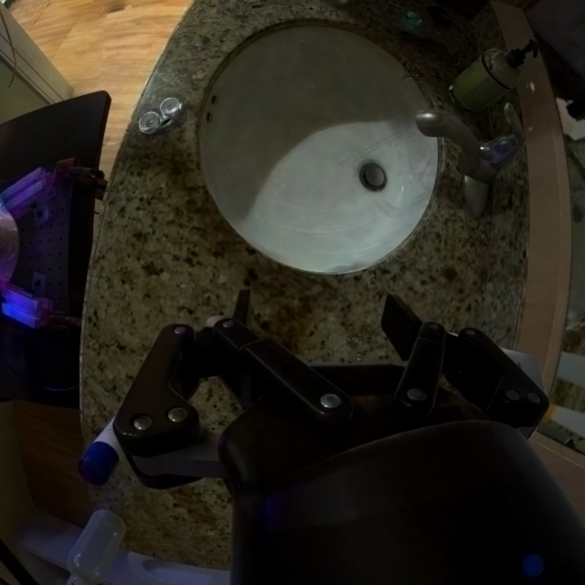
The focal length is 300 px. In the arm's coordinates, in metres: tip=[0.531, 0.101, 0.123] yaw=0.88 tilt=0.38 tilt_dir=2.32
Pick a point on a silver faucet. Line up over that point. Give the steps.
Silver faucet: at (473, 201)
Going straight down, the gripper lands at: (284, 291)
Offset right in the image ≈ 0.271 m
Offset up in the image ≈ 0.141 m
Image right, in the arm's axes = (cos(yaw), sin(yaw)) = (cos(0.88), sin(0.88)) = (0.637, 0.771)
Image up, in the arm's axes = (-sin(yaw), cos(yaw)) = (-0.771, 0.637)
Move = offset right · image right + offset up · image up = 0.271 · (0.637, 0.771) + 0.141 · (-0.771, 0.637) = (0.064, 0.299) m
New position = tip + move = (0.531, 0.101) + (0.064, 0.299) = (0.595, 0.400) m
Distance to move = √(0.064² + 0.299²) = 0.306 m
Lined up before moving (within 0.02 m)? 0.306 ≥ 0.02, so no
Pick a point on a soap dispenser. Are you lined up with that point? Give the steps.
Soap dispenser: at (464, 91)
Going straight down, the gripper lands at: (284, 291)
Offset right in the image ≈ 0.264 m
Offset up in the image ≈ 0.321 m
Image right, in the arm's axes = (cos(yaw), sin(yaw)) = (cos(0.88), sin(0.88)) = (0.637, 0.771)
Image up, in the arm's axes = (-sin(yaw), cos(yaw)) = (-0.771, 0.637)
Move = offset right · image right + offset up · image up = 0.264 · (0.637, 0.771) + 0.321 · (-0.771, 0.637) = (-0.079, 0.408) m
New position = tip + move = (0.531, 0.101) + (-0.079, 0.408) = (0.452, 0.509) m
Distance to move = √((-0.079)² + 0.408²) = 0.416 m
Lined up (within 0.02 m)? 0.416 ≥ 0.02, so no
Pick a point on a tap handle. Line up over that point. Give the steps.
Tap handle: at (503, 149)
Going straight down, the gripper lands at: (284, 291)
Offset right in the image ≈ 0.264 m
Offset up in the image ≈ 0.194 m
Image right, in the arm's axes = (cos(yaw), sin(yaw)) = (cos(0.88), sin(0.88)) = (0.637, 0.771)
Image up, in the arm's axes = (-sin(yaw), cos(yaw)) = (-0.771, 0.637)
Move = offset right · image right + offset up · image up = 0.264 · (0.637, 0.771) + 0.194 · (-0.771, 0.637) = (0.019, 0.327) m
New position = tip + move = (0.531, 0.101) + (0.019, 0.327) = (0.550, 0.428) m
Distance to move = √(0.019² + 0.327²) = 0.328 m
Lined up before moving (within 0.02 m)? 0.328 ≥ 0.02, so no
